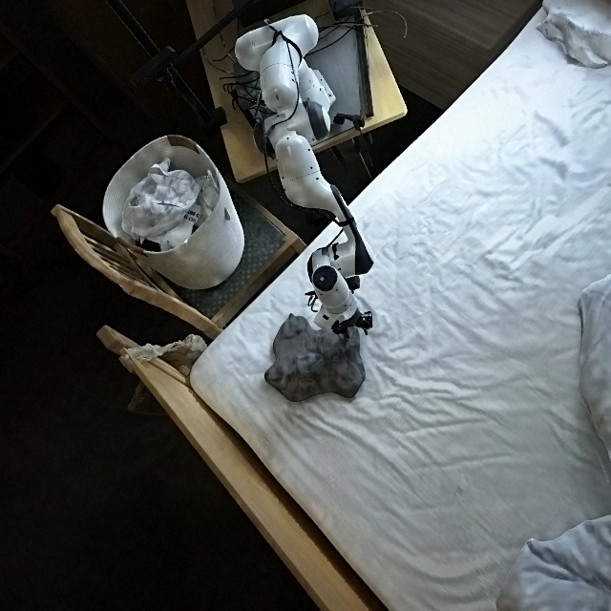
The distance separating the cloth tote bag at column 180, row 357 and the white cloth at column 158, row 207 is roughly 0.51m.
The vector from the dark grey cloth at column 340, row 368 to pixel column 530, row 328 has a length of 0.56m.
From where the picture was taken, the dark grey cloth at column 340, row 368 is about 2.15m away.
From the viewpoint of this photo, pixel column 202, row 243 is 2.21m away.
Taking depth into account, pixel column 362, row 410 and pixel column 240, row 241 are 0.73m apart.
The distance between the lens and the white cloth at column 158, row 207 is 2.19m.
